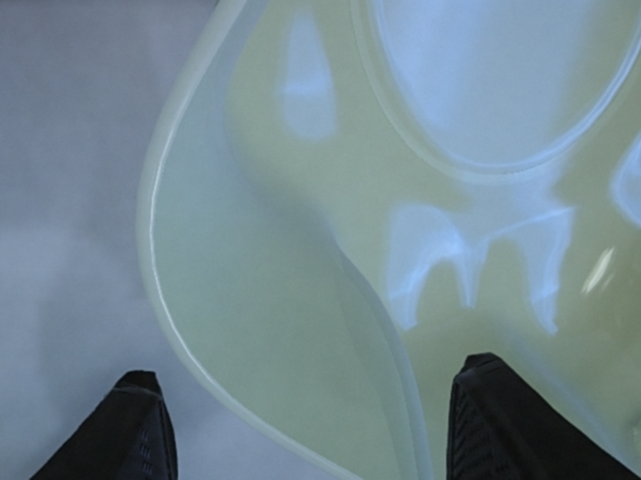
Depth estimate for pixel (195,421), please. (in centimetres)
Roughly 15.5 cm.

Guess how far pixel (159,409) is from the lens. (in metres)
About 0.112 m from the camera.

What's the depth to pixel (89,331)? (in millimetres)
Close to 138 mm.

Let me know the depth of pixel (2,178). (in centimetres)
12.4 cm or so.

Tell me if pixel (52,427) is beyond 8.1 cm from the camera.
yes

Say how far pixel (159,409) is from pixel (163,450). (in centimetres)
About 0.6 cm apart.

